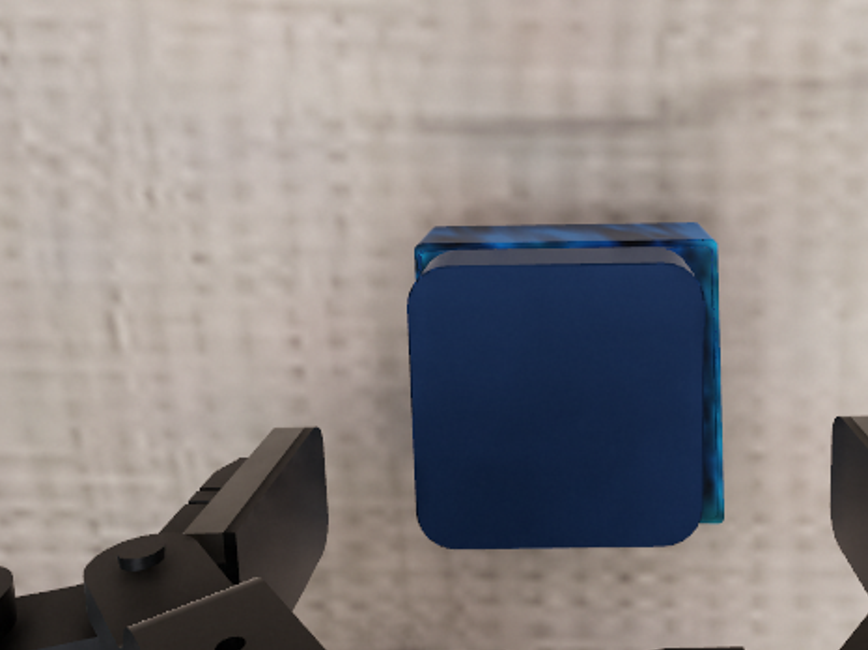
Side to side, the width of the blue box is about 6.7cm.
